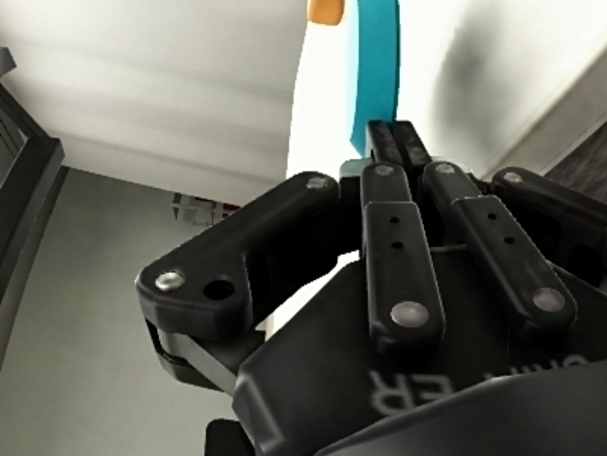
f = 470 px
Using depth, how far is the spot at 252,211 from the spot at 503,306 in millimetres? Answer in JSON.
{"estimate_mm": 59}
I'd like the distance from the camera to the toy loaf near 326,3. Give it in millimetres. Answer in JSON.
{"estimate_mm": 558}
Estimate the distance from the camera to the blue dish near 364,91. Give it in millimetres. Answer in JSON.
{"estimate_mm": 160}
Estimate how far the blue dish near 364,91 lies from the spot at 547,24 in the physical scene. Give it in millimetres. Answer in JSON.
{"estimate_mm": 68}
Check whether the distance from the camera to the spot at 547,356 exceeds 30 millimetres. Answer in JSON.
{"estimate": true}
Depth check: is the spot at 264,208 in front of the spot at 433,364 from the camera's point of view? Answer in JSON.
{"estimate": false}
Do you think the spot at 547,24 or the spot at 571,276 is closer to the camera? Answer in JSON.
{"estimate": "spot at 571,276"}
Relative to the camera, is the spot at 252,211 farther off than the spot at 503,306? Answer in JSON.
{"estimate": true}
